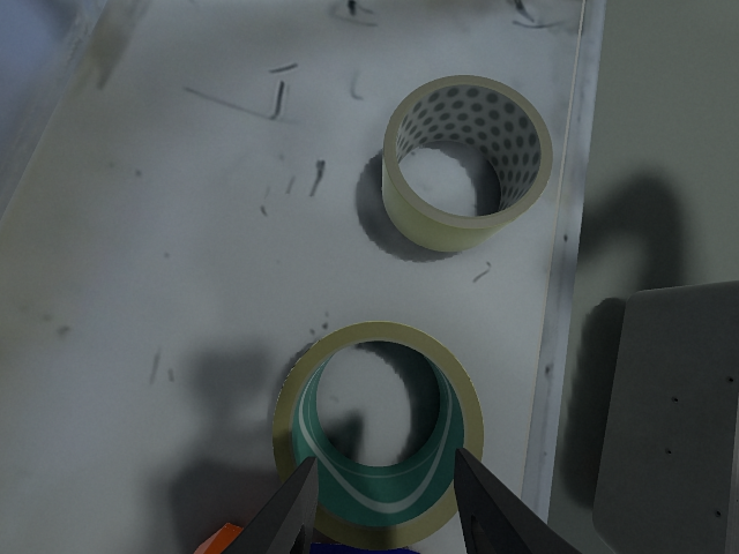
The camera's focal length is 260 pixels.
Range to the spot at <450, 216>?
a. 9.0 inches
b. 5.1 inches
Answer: b.
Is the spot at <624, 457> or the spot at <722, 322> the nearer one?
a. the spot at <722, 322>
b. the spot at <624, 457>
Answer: a.
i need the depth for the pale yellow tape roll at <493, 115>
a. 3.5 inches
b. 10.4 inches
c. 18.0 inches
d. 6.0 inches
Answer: d.
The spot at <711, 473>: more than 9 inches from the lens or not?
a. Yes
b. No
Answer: a.
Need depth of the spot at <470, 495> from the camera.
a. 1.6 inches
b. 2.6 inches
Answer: b.
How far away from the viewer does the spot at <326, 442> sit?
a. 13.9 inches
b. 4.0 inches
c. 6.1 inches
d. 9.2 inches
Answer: c.
